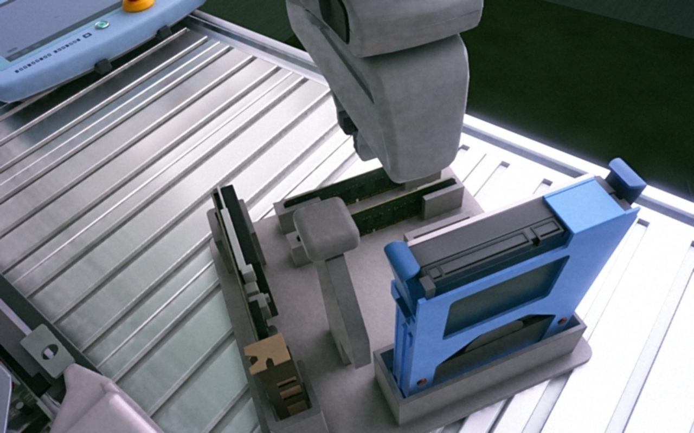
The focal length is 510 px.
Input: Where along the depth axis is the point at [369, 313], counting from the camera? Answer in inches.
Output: Approximately 14.5 inches.
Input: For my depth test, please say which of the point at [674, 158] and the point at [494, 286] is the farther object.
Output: The point at [674, 158].
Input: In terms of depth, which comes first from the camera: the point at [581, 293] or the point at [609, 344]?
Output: The point at [581, 293].
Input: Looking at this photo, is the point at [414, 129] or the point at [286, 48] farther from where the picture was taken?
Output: The point at [286, 48].
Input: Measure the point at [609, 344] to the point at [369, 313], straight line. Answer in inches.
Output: Approximately 6.4 inches.
